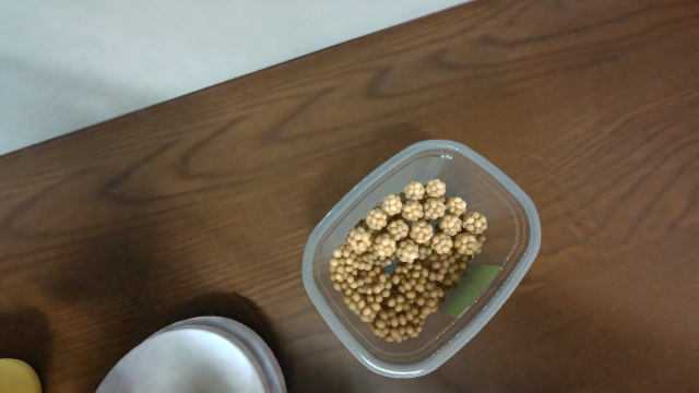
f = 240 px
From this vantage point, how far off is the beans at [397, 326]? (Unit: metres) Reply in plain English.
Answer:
The image puts the beans at [397, 326] at a depth of 0.181 m.
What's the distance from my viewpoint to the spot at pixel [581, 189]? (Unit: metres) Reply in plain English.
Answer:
The scene depth at the spot at pixel [581, 189] is 0.244 m.
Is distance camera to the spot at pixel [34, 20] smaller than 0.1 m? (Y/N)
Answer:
N
